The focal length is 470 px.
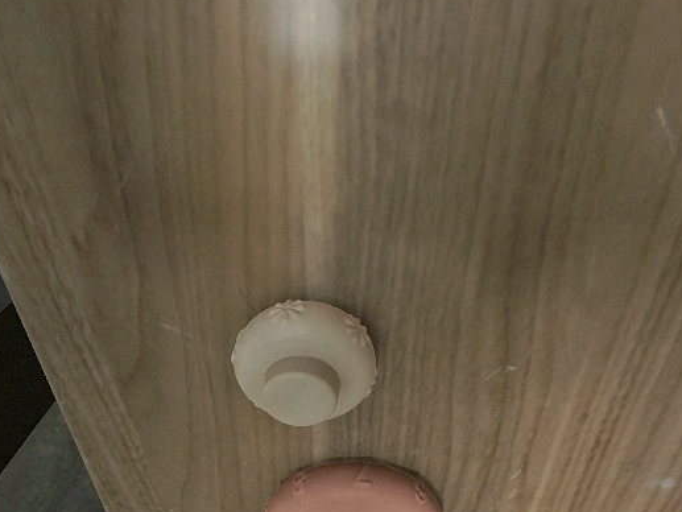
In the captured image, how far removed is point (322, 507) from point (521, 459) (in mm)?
92

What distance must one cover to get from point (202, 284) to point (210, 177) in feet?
0.14

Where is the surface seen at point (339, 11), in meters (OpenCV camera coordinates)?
(0.000, -0.063, 0.120)

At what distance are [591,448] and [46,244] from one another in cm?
23.2

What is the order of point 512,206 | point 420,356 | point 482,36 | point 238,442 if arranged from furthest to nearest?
point 238,442
point 420,356
point 512,206
point 482,36

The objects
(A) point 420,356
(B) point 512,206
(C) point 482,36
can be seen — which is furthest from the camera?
(A) point 420,356

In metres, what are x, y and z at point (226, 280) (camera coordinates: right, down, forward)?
(-0.040, 0.009, 0.165)

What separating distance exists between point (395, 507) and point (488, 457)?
0.05m

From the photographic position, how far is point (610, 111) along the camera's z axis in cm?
12.8

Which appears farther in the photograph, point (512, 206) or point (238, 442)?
point (238, 442)

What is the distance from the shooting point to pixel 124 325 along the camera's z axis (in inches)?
7.03

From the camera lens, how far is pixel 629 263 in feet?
0.50

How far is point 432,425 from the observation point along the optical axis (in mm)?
199

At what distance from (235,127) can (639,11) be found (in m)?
0.11

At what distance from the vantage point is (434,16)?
0.12 meters

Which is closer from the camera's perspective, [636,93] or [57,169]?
[636,93]

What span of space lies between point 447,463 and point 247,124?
0.17 m

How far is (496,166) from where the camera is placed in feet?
0.46

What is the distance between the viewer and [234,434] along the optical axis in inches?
8.20

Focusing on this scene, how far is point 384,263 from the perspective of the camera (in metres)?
0.16

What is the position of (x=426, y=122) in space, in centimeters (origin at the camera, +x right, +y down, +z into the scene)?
(2.5, -3.9, 13.3)

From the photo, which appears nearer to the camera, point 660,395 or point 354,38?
point 354,38

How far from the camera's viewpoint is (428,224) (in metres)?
0.15
